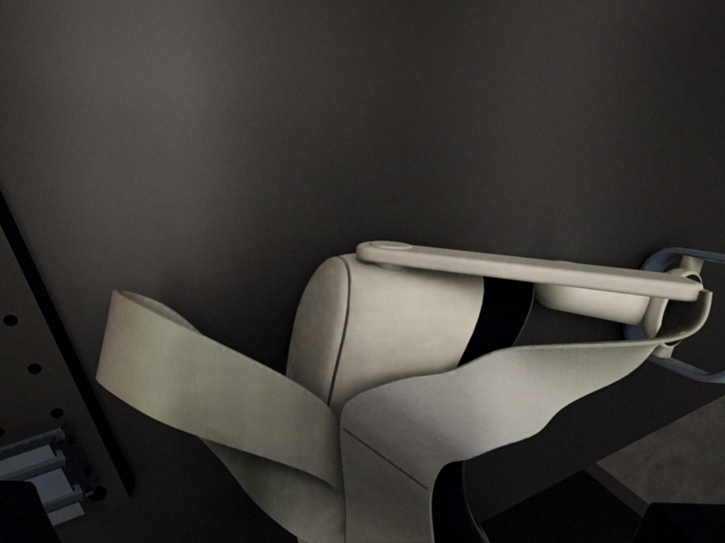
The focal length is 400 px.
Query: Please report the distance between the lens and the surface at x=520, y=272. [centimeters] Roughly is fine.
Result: 16
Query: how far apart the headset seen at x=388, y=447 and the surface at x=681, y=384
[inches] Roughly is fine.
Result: 14
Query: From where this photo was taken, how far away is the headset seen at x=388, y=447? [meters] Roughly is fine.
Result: 0.15
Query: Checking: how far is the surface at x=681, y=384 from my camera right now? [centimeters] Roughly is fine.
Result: 36
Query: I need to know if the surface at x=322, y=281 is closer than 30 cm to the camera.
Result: Yes
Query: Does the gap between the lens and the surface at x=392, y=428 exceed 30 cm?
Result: No
